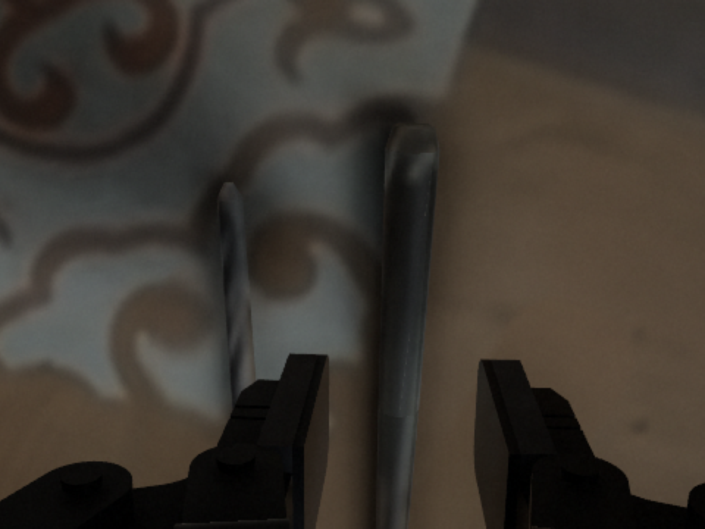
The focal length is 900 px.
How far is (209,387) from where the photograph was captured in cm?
19.6

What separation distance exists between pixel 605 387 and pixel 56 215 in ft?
0.398

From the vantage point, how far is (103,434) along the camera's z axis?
0.200 meters

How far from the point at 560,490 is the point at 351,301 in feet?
0.277

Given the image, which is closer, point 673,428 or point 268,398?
point 268,398

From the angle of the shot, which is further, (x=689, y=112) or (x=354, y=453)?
(x=354, y=453)

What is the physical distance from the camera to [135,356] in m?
0.194

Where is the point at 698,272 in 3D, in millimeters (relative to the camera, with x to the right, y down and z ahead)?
(71, 2, 184)

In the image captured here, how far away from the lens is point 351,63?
17.4 centimetres

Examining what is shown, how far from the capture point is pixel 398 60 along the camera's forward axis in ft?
0.571

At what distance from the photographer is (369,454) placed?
0.653 ft

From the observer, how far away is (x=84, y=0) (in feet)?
0.566

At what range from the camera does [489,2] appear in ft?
0.558

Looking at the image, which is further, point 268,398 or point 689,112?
point 689,112

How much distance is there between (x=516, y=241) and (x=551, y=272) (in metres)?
0.010

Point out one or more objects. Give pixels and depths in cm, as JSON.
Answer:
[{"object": "grey metal rod", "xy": [398, 281], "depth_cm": 17.7}]

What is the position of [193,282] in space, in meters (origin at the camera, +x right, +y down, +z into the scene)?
(-0.033, 0.004, 0.189)

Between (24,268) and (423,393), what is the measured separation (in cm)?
8.9
